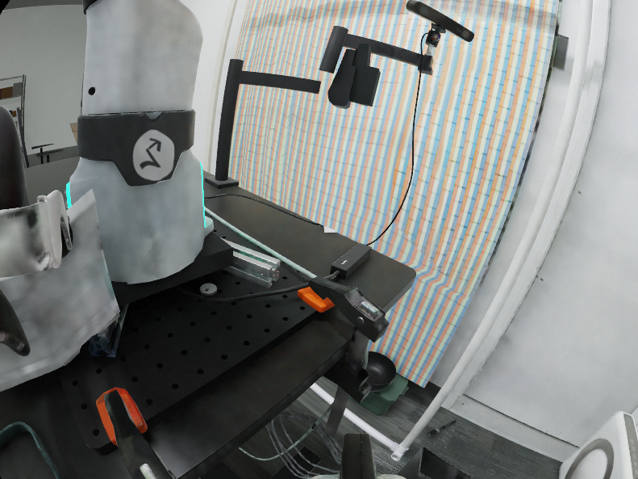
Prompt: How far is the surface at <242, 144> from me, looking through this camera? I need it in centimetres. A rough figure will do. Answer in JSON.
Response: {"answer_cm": 147}

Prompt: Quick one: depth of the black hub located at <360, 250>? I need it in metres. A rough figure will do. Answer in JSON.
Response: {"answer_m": 0.43}

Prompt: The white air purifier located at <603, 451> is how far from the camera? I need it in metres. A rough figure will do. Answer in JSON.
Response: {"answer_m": 0.47}

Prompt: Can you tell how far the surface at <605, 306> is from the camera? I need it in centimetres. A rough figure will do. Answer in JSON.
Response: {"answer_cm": 69}

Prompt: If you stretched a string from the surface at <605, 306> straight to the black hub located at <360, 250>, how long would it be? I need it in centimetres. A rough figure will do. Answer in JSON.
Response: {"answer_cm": 107}

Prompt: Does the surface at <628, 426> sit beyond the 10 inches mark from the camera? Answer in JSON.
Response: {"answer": true}

